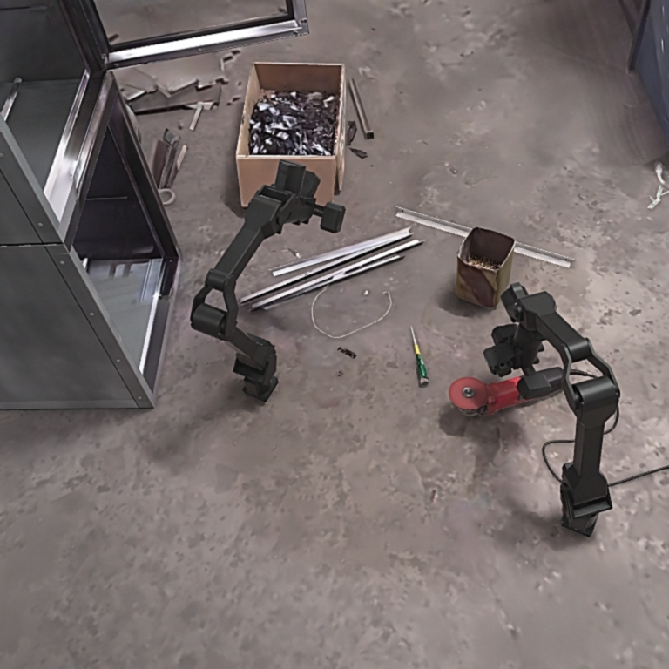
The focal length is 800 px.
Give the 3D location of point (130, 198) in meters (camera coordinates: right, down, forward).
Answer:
(-0.496, -0.331, 1.940)

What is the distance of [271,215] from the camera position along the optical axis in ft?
5.215

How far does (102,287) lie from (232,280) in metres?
0.681

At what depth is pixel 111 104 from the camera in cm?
167.4

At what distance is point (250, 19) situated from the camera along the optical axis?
5.314ft

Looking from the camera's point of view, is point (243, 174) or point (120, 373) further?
point (243, 174)

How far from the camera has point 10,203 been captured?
1.344 m

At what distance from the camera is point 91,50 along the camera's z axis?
63.57 inches

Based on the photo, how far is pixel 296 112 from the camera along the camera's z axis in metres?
2.272

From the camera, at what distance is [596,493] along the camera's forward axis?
5.068ft

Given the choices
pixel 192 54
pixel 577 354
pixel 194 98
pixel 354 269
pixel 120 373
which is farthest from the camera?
pixel 194 98

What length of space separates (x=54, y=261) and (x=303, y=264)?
2.568 feet

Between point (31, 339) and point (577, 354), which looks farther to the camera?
point (31, 339)

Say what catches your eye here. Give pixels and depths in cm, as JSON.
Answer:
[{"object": "red angle grinder", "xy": [464, 388], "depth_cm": 176.2}, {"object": "olive screw tin", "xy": [486, 293], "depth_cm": 193.1}, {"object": "silver metal angle strip", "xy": [451, 226], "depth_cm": 214.1}, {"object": "grey metal cabinet", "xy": [91, 353], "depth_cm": 171.7}]

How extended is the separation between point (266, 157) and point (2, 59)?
72.6cm

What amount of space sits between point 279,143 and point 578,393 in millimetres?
1202

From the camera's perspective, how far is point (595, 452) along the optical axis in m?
1.474

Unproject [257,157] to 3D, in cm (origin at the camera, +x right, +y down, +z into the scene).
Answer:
(-20.8, -47.7, 215.3)
